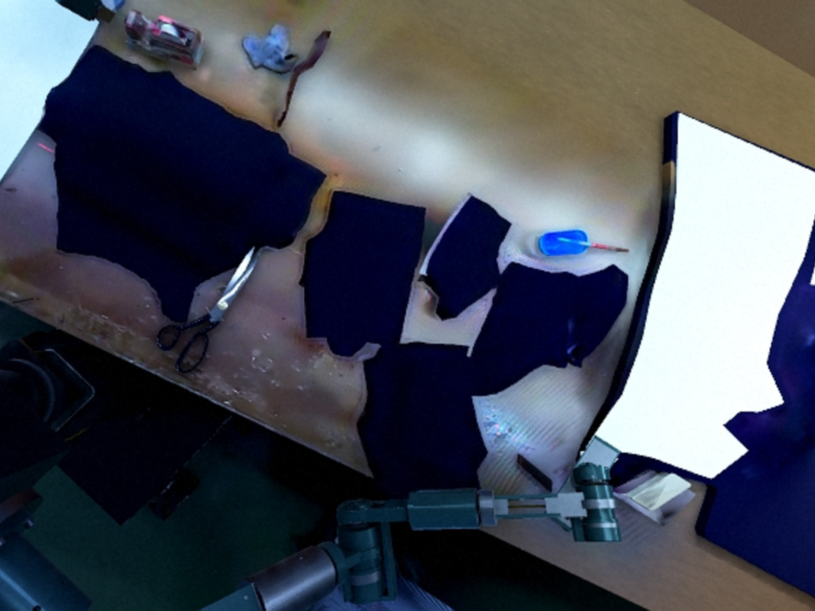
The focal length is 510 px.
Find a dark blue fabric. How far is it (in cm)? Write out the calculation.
Position in the image: (188, 205)
Edge pixels: (45, 114), (259, 248)
Apparent size = √((259 - 45)² + (248 - 114)²) = 252 px
True size ≈ 49.5 cm
Distance from the camera = focal length · true size / apparent size = 510 · 49.5 / 252 = 100.2 cm
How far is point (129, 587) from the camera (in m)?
1.689
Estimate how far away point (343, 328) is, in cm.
104.9
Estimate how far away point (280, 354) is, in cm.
103.1
